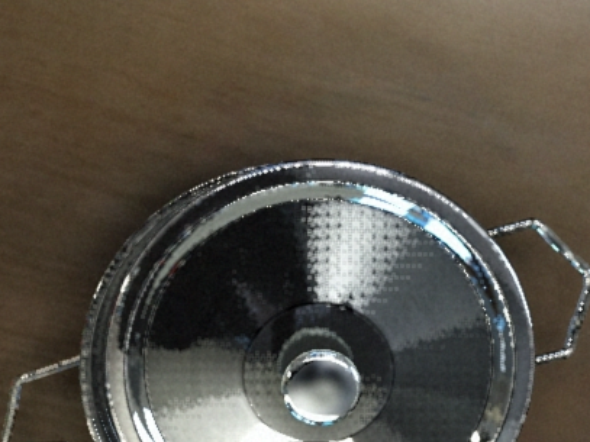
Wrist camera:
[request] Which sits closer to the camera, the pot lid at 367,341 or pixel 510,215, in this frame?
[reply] The pot lid at 367,341 is closer to the camera.
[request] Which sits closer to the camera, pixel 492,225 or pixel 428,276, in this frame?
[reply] Pixel 428,276 is closer to the camera.
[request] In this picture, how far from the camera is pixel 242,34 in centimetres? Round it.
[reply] It's roughly 22 centimeters from the lens.
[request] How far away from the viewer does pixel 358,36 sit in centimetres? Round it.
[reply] Depth: 22 centimeters.
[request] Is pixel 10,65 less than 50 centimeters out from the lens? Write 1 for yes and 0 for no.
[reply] 1
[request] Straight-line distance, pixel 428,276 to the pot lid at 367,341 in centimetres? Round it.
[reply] The distance is about 2 centimeters.
